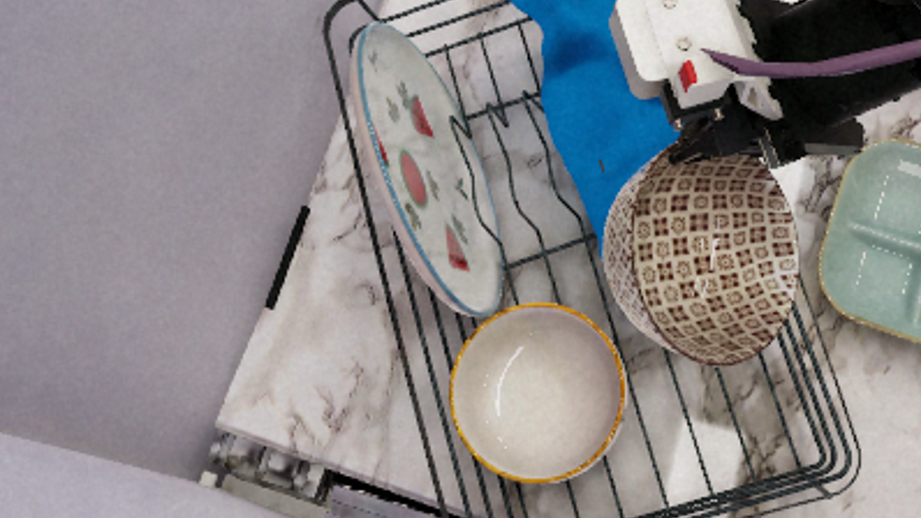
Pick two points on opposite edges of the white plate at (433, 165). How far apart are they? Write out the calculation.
Real size ≈ 20.4 cm
Edges: (376, 23), (473, 316)
Apparent size = √((473 − 376)² + (316 − 23)²) = 309 px
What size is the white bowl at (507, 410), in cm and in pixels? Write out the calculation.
Real size ≈ 11.4 cm
Edges: (538, 302), (538, 482)
Apparent size = 482 − 302 = 180 px
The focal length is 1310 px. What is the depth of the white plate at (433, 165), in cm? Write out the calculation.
Depth = focal length × real size / apparent size = 1310 × 20.4 / 309 = 86.5 cm
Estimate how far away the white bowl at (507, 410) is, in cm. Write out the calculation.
Depth = focal length × real size / apparent size = 1310 × 11.4 / 180 = 83.0 cm
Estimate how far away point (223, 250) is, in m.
0.877
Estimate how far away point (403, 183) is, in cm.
84.4
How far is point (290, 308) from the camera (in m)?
0.957
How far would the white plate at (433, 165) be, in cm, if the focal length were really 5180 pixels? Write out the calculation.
Depth = focal length × real size / apparent size = 5180 × 20.4 / 309 = 342.0 cm
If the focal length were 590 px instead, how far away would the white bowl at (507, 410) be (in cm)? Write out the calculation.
Depth = focal length × real size / apparent size = 590 × 11.4 / 180 = 37.4 cm
